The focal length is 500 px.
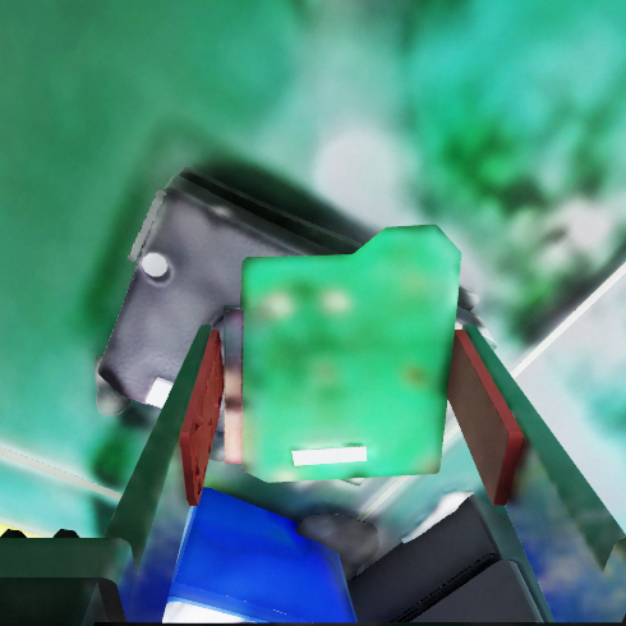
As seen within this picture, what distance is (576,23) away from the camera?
180 millimetres

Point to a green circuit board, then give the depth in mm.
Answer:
(366,355), 142 mm

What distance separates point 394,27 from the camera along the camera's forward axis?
17.5cm

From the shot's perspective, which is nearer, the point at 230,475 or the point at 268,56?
the point at 268,56

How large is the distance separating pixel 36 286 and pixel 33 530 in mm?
160

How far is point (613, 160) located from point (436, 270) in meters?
0.131

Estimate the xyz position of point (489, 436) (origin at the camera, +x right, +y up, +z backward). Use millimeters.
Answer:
(40, -28, -117)

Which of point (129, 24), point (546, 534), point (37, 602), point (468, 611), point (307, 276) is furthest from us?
point (468, 611)

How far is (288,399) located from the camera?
0.483ft

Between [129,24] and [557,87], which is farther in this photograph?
[557,87]

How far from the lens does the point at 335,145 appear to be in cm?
19.5

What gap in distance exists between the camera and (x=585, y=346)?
0.256 meters

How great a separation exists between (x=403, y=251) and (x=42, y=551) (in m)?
0.097

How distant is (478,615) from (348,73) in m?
0.251

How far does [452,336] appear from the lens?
5.56 inches

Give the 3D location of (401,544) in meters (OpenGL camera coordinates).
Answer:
(0.054, -0.141, -0.317)

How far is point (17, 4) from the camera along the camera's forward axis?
161mm

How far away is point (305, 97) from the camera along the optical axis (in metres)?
0.185
